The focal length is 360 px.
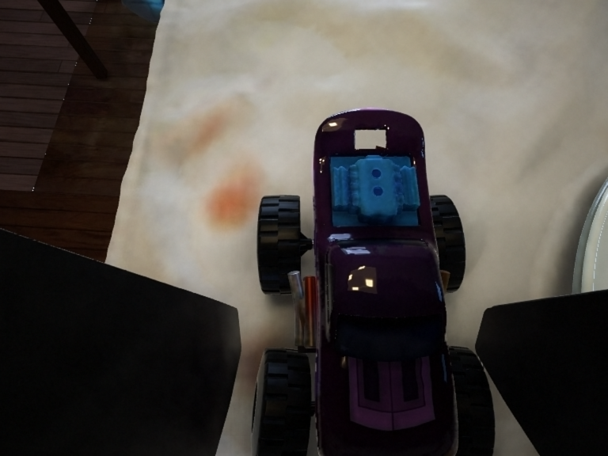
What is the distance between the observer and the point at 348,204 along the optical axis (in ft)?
0.238

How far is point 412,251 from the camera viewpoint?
65 millimetres

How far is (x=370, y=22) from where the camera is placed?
0.141 meters

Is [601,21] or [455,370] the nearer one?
[455,370]

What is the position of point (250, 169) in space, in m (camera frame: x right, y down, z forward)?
(-0.018, -0.020, 0.122)

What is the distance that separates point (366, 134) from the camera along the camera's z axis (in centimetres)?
12.8

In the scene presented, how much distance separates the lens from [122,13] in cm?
135.0

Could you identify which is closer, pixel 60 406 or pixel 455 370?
pixel 60 406

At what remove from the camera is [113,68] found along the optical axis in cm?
126.8

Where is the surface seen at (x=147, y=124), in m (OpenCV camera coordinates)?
(-0.056, -0.037, 0.128)

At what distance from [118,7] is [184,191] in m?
1.630

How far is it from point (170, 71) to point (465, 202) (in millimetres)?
119

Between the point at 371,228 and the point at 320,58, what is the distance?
0.095m

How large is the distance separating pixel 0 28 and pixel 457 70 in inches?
71.30

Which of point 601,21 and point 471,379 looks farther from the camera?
point 601,21

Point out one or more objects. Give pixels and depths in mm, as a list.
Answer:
- toy monster truck (384, 366): 63 mm
- plate (575, 283): 95 mm

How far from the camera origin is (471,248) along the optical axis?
4.50 inches

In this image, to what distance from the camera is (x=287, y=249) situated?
0.087 m
